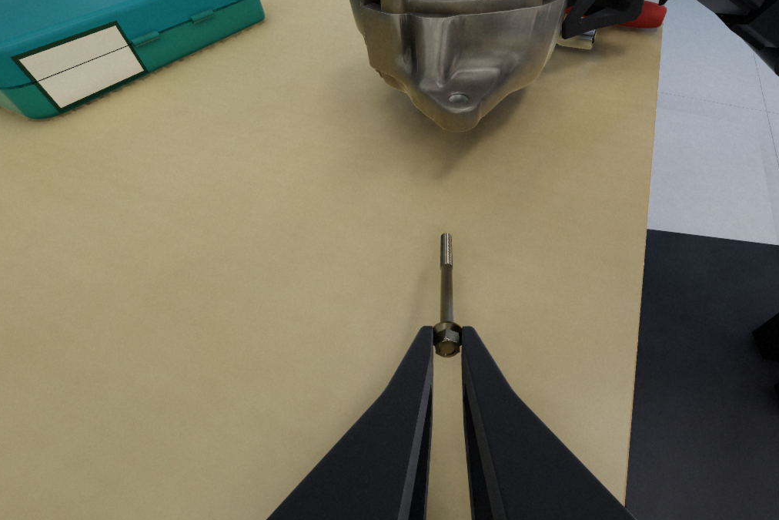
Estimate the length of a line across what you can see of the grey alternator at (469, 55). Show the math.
True size ≈ 10.9 cm
Endpoints: (368, 56), (551, 55)
Apparent size = sqrt((551 - 368)^2 + (56 - 55)^2) = 183 px
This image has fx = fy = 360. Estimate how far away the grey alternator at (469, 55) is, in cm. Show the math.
Depth = focal length * true size / apparent size = 360 * 10.9 / 183 = 21.4 cm
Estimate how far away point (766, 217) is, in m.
1.165
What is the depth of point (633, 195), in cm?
21.1
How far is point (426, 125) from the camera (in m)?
0.266
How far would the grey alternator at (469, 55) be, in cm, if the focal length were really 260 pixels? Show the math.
Depth = focal length * true size / apparent size = 260 * 10.9 / 183 = 15.5 cm
